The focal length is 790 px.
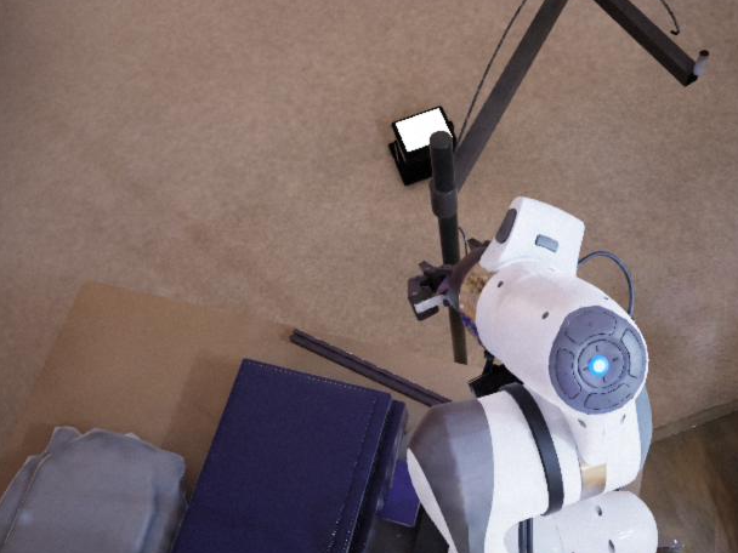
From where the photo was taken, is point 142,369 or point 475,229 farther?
point 475,229

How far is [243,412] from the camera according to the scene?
4.659 ft

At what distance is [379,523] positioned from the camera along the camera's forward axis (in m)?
1.429

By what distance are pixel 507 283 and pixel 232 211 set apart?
85.93 inches

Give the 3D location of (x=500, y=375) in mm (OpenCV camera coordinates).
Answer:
(117, 88, 700)

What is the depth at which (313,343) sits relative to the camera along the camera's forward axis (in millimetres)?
1579

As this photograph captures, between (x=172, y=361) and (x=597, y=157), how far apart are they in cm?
161.5

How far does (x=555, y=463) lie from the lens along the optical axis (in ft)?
1.844

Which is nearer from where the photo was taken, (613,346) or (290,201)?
(613,346)

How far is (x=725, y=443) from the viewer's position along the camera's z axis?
7.103 feet

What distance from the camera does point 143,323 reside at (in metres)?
1.681

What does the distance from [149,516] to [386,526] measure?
41.7 centimetres

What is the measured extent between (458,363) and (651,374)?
38.08 inches

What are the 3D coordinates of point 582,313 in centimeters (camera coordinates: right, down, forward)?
(14.1, 2.5, 52.4)

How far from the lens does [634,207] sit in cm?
250.6

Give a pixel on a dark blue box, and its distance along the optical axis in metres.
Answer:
(313, 442), 1.379 metres

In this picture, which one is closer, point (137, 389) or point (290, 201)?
point (137, 389)

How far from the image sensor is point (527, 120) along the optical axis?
270.5 cm
